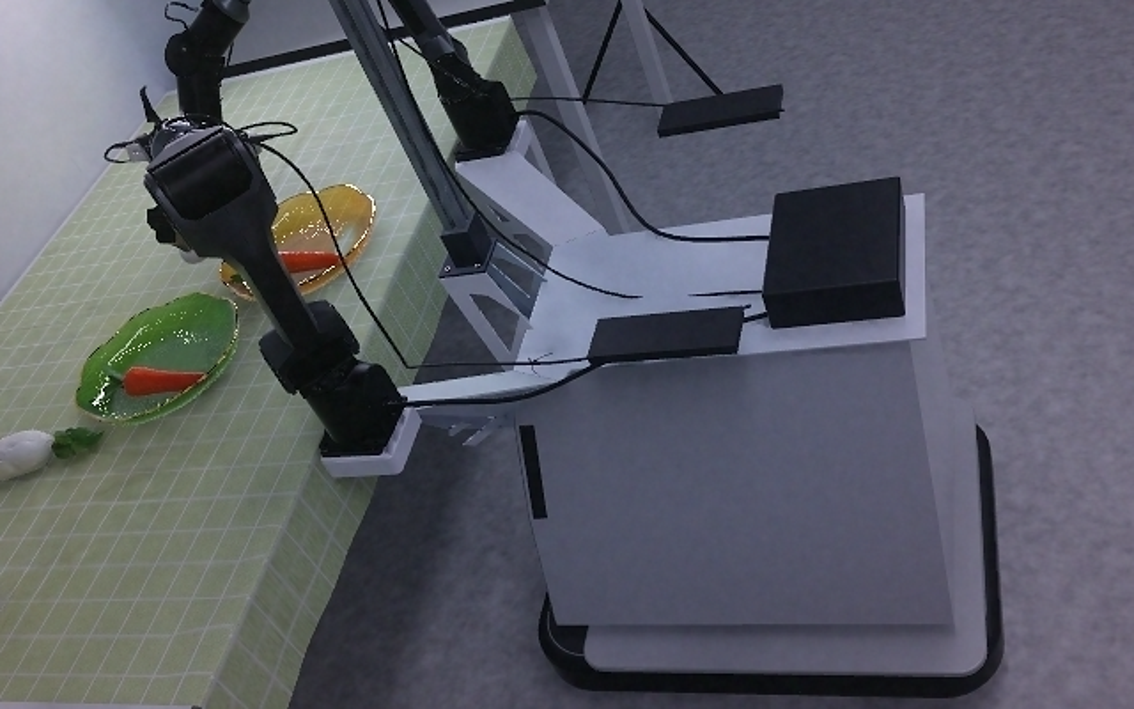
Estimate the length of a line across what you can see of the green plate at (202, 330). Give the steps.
Real size ≈ 24.0 cm
Edge pixels: (96, 419), (227, 297)
Size in pixels = √((227 - 96)² + (419 - 297)²) = 179 px
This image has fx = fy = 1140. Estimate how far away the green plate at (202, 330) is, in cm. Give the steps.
Distance from the camera = focal length · real size / size in pixels = 1140 · 24.0 / 179 = 152.8 cm
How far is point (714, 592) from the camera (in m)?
1.675
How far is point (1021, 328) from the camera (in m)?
2.142
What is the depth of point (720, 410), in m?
1.468
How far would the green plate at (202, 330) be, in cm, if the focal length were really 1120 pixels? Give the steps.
Distance from the camera = focal length · real size / size in pixels = 1120 · 24.0 / 179 = 150.2 cm
